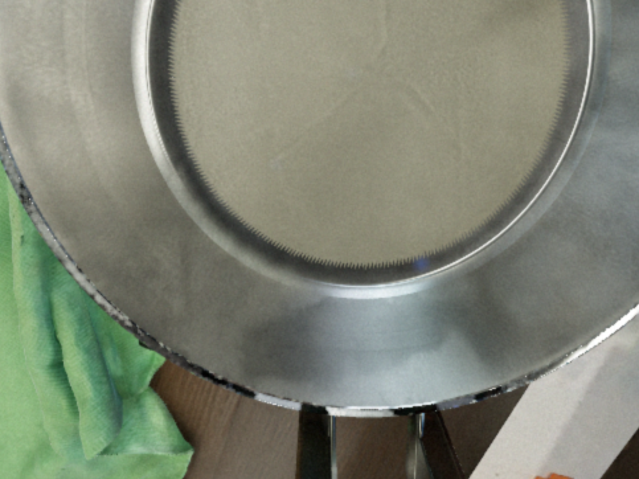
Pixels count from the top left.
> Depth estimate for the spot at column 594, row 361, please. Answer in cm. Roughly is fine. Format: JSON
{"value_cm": 107}
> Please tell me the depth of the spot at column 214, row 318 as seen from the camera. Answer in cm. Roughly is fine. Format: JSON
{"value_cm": 9}
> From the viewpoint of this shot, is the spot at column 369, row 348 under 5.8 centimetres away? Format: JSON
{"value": false}
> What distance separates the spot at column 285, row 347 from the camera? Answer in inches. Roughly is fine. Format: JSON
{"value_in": 4}
